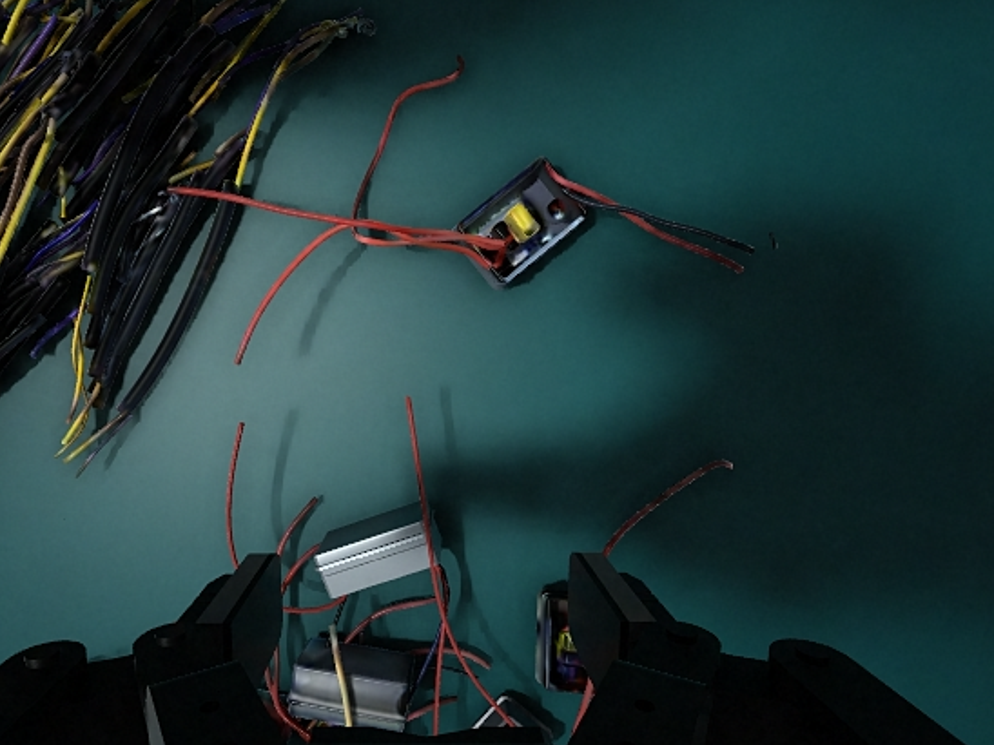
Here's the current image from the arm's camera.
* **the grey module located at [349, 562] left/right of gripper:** left
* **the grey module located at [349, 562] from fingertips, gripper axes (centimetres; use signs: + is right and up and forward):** (-2.8, -2.3, 7.2)
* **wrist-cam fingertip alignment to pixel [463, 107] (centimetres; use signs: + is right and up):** (1.4, 14.3)
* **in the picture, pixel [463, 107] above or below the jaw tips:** above
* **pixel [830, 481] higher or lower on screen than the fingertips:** higher
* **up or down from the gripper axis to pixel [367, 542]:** down
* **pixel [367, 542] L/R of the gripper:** left
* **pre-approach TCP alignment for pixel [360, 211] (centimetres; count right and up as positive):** (-2.4, 10.7)
